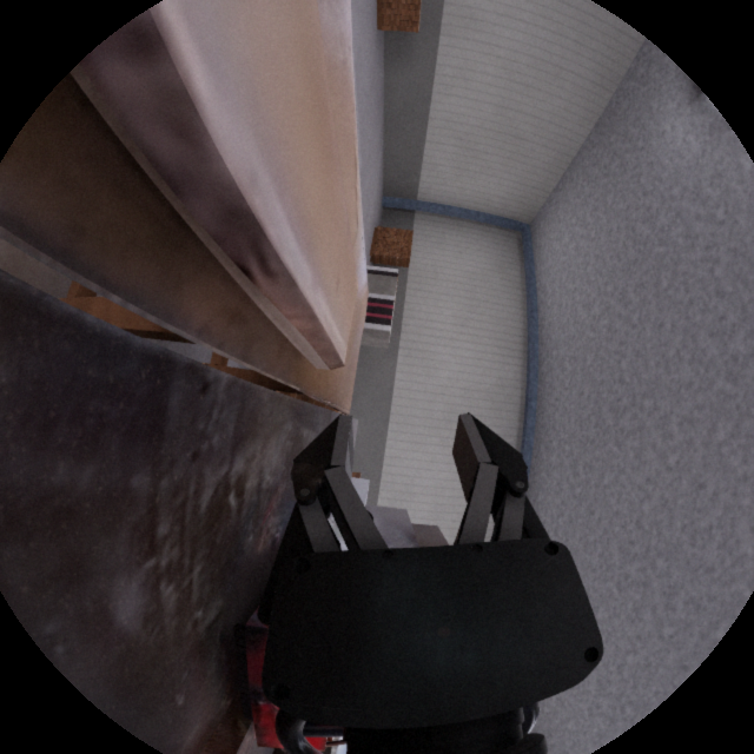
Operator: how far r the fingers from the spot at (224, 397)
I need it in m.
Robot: Distance is 0.148 m.
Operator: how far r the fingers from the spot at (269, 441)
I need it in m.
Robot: Distance is 0.224 m.
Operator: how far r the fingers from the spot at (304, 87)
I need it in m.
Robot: Distance is 0.205 m.
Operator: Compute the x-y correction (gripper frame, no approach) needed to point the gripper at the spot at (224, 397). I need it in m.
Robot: Move the gripper 0.136 m left and 0.015 m down.
